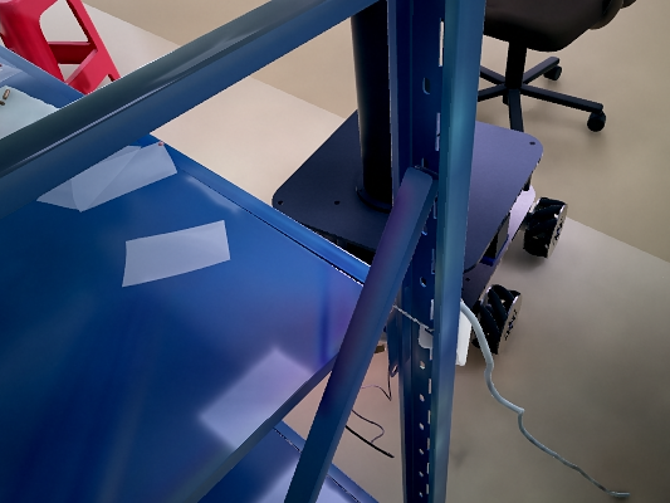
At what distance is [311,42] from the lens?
7.990 ft

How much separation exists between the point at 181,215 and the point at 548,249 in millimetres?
1029

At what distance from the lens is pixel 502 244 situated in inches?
53.04

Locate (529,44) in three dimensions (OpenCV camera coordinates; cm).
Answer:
(46.9, -49.8, 147.8)

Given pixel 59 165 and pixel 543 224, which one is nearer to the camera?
pixel 59 165

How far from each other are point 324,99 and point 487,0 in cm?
72.4

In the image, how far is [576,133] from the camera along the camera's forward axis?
1865mm

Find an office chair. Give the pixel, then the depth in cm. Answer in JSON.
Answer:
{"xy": [544, 32], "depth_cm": 143.9}

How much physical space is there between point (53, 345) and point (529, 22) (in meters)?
1.319

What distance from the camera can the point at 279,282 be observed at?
553 millimetres

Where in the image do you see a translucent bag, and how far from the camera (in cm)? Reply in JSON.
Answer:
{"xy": [153, 267], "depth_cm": 57.7}

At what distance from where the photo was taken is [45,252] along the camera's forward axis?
0.611 metres

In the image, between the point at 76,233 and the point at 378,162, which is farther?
the point at 378,162

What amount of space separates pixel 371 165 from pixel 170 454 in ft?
2.888

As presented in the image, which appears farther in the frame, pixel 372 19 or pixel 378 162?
pixel 378 162

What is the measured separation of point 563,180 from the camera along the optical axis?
1.719 meters

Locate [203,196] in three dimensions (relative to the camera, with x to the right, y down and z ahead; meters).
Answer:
(-0.138, -0.057, 0.648)

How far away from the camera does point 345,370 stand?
0.457 metres

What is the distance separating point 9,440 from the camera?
18.37 inches
